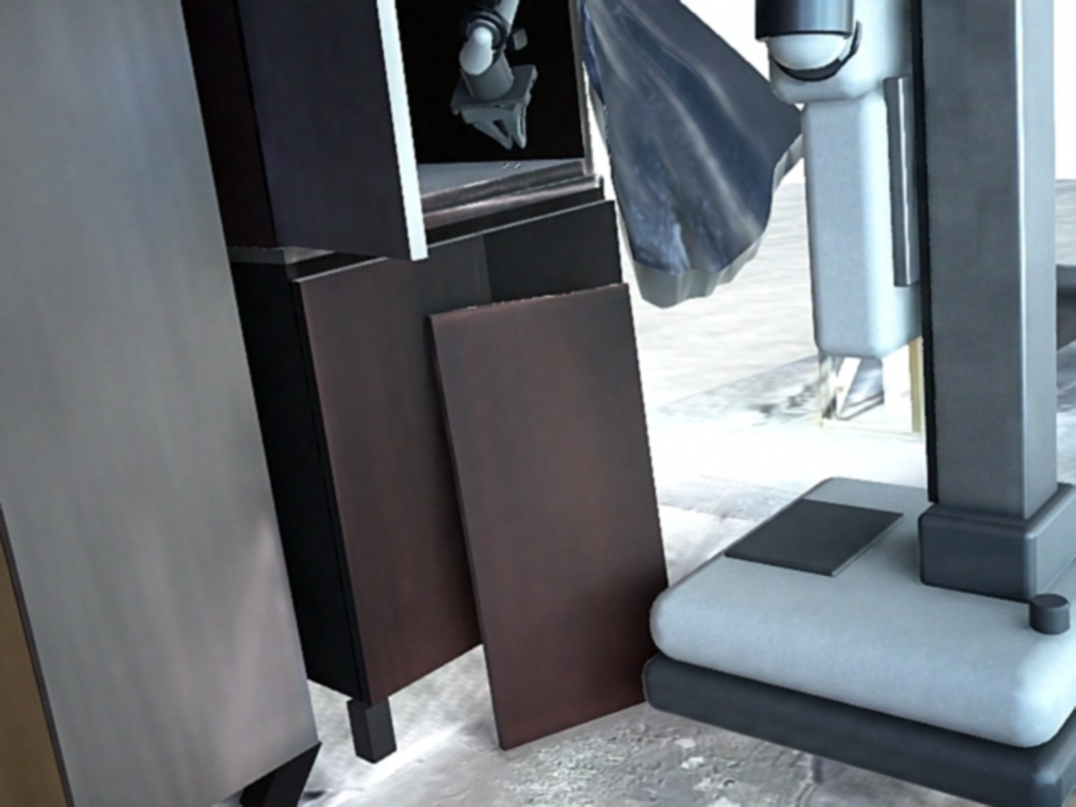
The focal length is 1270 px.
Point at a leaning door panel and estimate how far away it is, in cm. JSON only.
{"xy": [535, 520], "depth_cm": 156.9}
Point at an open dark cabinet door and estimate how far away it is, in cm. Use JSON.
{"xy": [346, 201], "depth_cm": 125.1}
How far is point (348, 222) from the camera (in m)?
1.259
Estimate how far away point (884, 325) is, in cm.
137.0
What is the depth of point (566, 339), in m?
1.573
